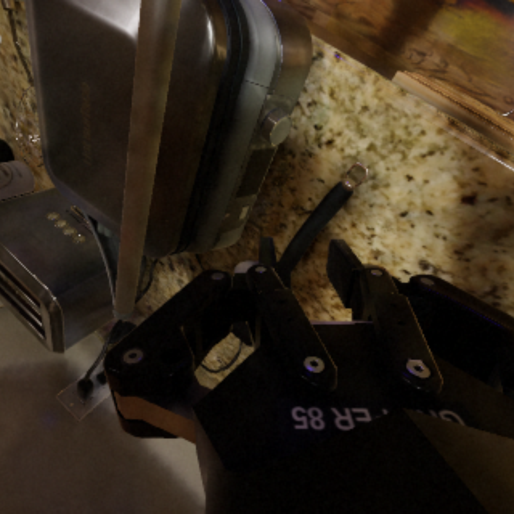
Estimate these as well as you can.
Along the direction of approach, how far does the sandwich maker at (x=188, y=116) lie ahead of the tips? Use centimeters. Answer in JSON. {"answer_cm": 13.2}
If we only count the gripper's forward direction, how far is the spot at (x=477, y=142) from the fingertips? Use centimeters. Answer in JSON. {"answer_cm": 13.1}
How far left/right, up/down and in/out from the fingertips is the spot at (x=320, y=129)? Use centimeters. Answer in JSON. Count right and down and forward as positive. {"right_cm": 4.8, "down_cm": -5.3, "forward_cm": 20.4}
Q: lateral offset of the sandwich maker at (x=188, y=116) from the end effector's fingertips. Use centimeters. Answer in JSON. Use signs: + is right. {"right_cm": -8.2}
